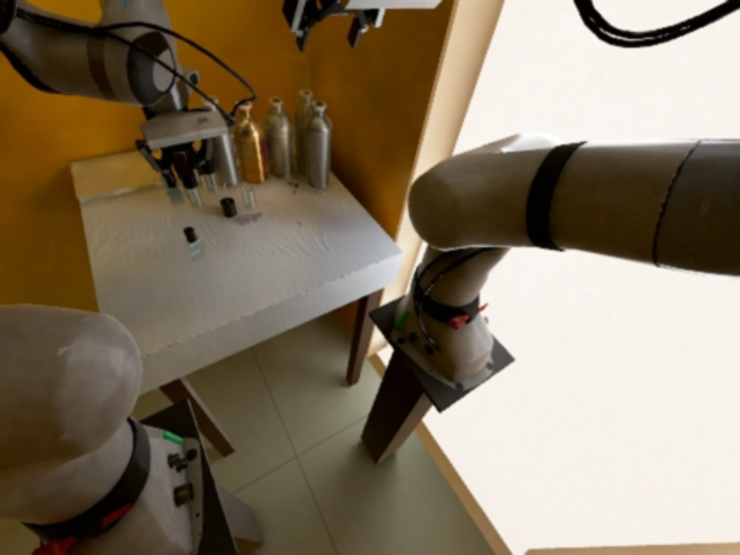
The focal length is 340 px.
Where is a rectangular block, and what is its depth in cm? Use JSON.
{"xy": [127, 175], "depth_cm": 86.3}
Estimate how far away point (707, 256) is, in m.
0.257
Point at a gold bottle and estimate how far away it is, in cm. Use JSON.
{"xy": [252, 139], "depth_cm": 82.3}
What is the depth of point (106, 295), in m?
0.655
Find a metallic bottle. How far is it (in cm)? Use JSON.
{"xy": [279, 133], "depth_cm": 84.6}
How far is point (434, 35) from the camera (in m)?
0.612
